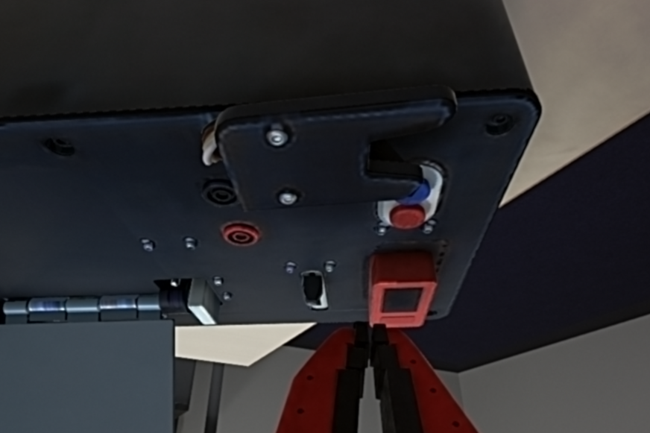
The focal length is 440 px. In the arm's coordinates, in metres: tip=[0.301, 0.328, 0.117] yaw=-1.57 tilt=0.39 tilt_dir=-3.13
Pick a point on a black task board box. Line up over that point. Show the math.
Black task board box: at (70, 138)
Going straight down, the gripper lands at: (317, 232)
Offset right in the picture ≈ -0.065 m
Offset up in the picture ≈ 0.049 m
Picture right, in the arm's axes = (cos(yaw), sin(yaw)) = (cos(-1.57), sin(-1.57)) = (0.001, -1.000)
Picture up, in the arm's axes = (-sin(yaw), cos(yaw)) = (1.000, 0.001)
Move = offset right × picture right + offset up × picture up = -0.065 × (0.001, -1.000) + 0.049 × (1.000, 0.001) = (0.049, 0.065) m
Target = tip + move = (0.301, 0.328) + (0.049, 0.065) = (0.350, 0.393) m
Length of the move = √(0.049² + 0.065²) = 0.081 m
Lined up before moving (within 0.02 m)? 0.081 ≥ 0.02, so no
